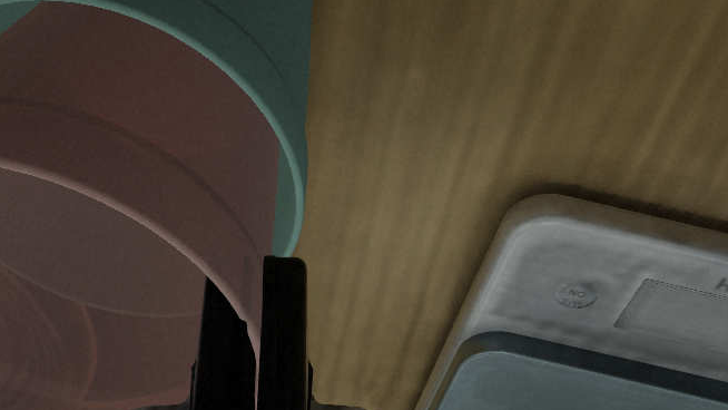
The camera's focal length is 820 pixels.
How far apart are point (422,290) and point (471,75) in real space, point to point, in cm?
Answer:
8.6
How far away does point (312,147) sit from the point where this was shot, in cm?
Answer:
24.7
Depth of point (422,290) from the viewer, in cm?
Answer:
28.2
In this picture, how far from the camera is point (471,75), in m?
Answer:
0.226
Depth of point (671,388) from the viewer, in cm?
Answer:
26.3
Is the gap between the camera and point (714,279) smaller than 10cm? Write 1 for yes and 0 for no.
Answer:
0
